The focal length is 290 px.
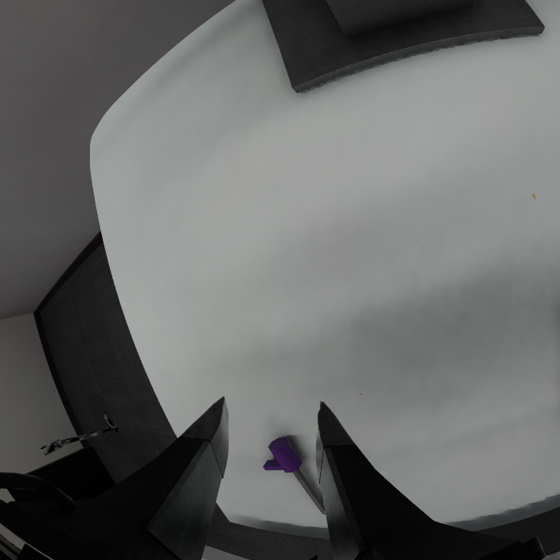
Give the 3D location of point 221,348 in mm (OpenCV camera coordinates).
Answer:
(-46, 54, 220)

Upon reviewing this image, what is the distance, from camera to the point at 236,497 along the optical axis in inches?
9.82

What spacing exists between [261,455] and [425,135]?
0.881ft

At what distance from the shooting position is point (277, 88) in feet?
0.552

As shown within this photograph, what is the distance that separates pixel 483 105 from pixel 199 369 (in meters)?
0.284

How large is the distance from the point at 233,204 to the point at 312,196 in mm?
59

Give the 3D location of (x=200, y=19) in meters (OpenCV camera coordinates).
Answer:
(-0.177, -0.566, 0.429)

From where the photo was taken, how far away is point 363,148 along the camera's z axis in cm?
15.1

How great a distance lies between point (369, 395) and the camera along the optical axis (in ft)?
0.558

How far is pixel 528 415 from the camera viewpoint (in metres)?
0.121

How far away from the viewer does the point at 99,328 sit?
161.3 cm

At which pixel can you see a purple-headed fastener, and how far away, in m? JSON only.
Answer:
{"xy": [281, 453], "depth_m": 0.188}

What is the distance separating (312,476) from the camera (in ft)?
0.655

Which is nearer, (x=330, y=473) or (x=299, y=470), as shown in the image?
(x=330, y=473)

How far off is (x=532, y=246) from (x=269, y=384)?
0.196m

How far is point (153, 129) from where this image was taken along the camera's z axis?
22.8 cm

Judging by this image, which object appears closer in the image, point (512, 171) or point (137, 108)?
point (512, 171)

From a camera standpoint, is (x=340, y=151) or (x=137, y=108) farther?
(x=137, y=108)
